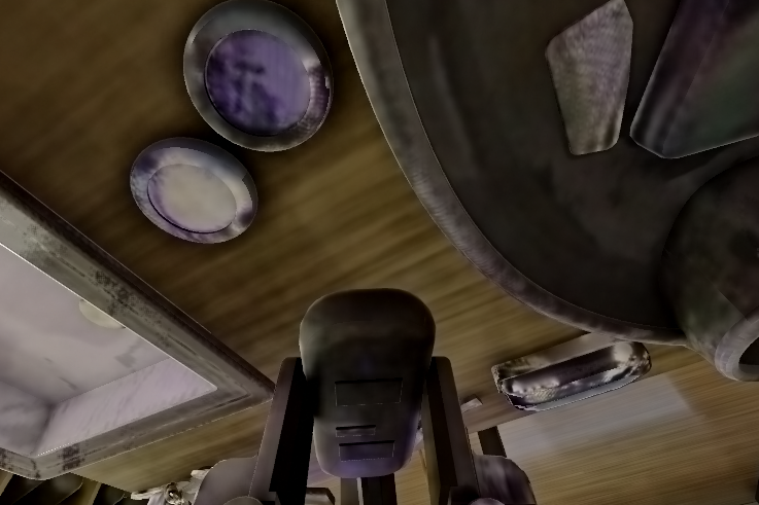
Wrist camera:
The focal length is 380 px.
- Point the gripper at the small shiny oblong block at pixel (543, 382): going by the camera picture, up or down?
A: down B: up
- A
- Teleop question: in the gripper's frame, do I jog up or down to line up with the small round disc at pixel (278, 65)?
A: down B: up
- B
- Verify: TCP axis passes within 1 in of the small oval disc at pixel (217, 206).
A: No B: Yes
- A
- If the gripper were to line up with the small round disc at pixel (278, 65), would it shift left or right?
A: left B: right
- A
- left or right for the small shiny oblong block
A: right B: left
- A
